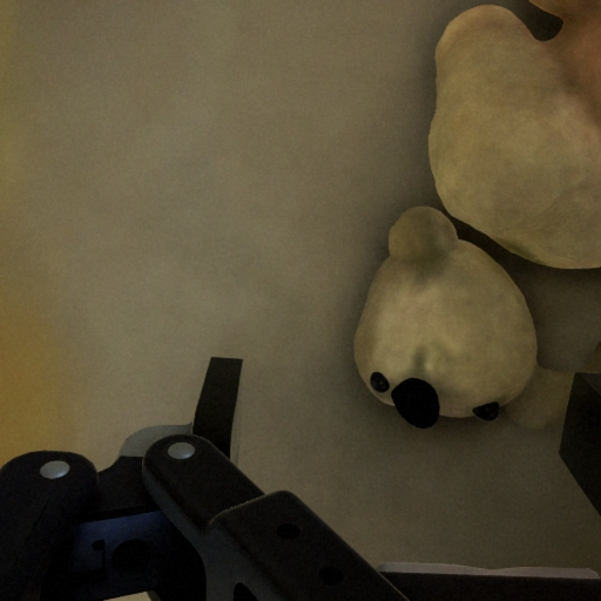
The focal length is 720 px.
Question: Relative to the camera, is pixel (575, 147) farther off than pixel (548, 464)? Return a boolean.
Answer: false

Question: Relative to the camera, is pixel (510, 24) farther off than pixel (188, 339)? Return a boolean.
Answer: false

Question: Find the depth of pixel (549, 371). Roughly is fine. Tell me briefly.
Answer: Maybe 22 centimetres.

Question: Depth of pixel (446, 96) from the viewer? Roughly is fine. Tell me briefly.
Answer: About 20 centimetres from the camera.

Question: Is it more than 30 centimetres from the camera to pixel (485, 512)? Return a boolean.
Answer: false

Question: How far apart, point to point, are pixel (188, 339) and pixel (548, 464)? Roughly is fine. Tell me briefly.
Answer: Looks like 12 centimetres.

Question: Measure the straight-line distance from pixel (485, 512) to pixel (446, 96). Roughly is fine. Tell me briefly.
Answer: ~12 centimetres

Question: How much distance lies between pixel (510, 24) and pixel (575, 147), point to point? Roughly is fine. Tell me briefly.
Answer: Estimated: 5 centimetres.

